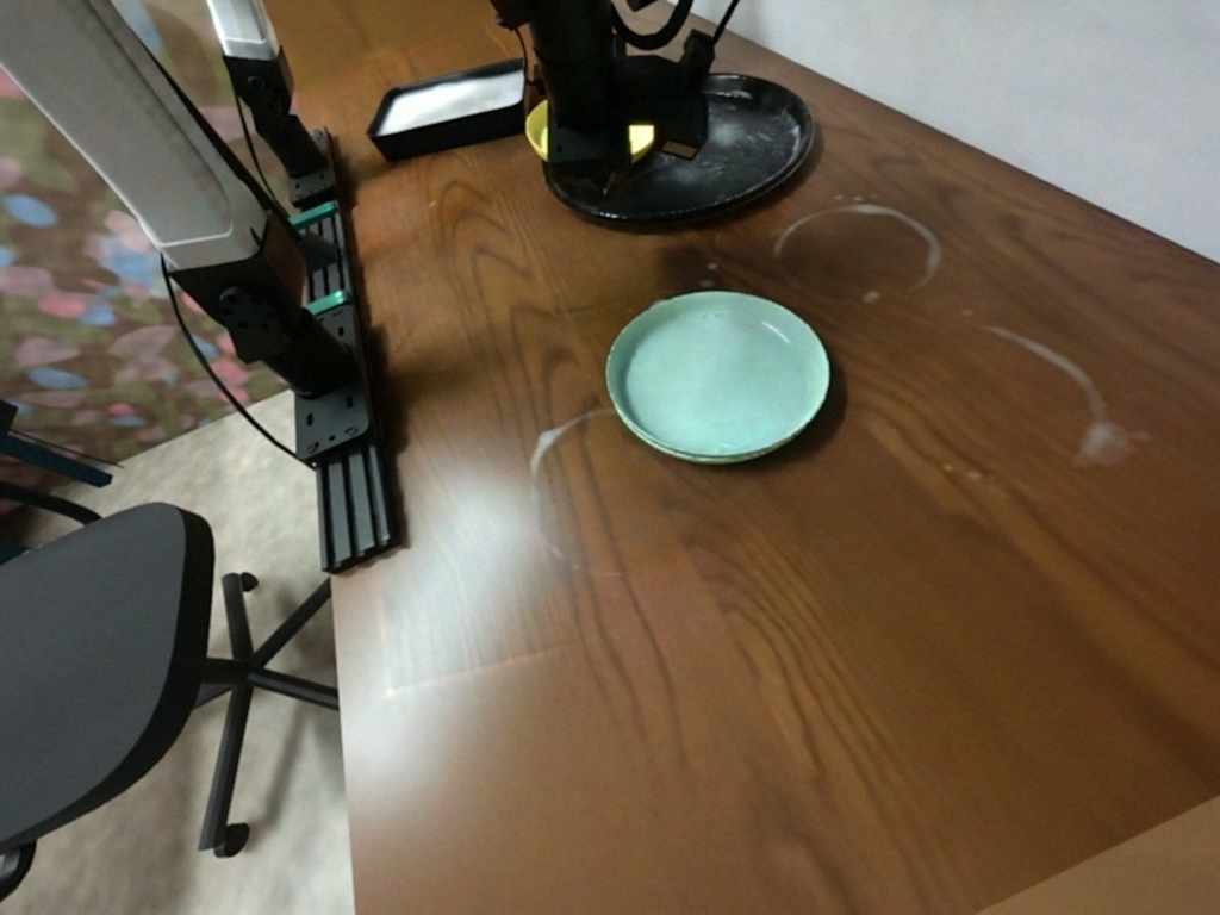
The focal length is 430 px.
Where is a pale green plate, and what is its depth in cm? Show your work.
Pixel: (727, 372)
Edge pixels: (606, 375), (828, 375)
Size in pixels = 828 - 606 = 222 px
Real size ≈ 18.6 cm
Depth = focal length × real size / size in pixels = 430 × 18.6 / 222 = 36.0 cm
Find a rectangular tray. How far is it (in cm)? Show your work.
Pixel: (487, 88)
Edge pixels: (365, 133), (529, 93)
Size in pixels = √((529 - 365)² + (133 - 93)²) = 169 px
Real size ≈ 28.0 cm
Depth = focal length × real size / size in pixels = 430 × 28.0 / 169 = 71.2 cm
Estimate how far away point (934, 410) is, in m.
0.345
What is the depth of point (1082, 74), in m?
0.395
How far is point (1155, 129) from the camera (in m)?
0.369
